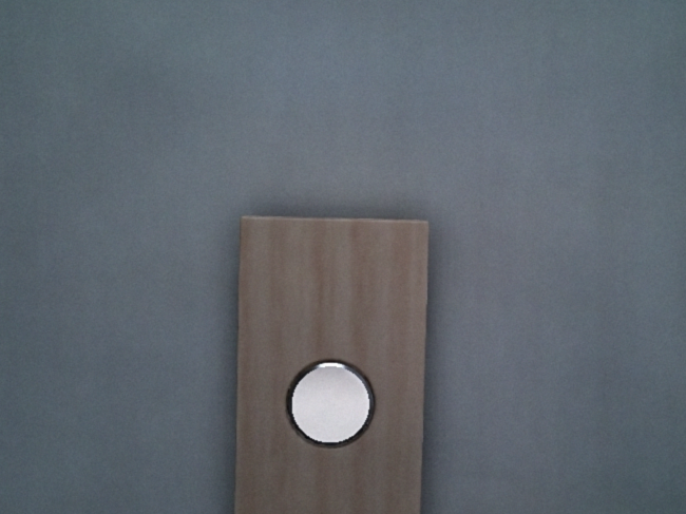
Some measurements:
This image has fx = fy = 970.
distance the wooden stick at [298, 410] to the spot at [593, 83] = 0.043 metres
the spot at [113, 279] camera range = 0.096 metres
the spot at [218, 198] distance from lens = 0.096 metres
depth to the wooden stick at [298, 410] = 0.090 metres
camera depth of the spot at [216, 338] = 0.097 metres
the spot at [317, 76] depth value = 0.096 metres
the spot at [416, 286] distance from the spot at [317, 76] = 0.023 metres
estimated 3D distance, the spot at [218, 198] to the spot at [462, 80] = 0.027 metres
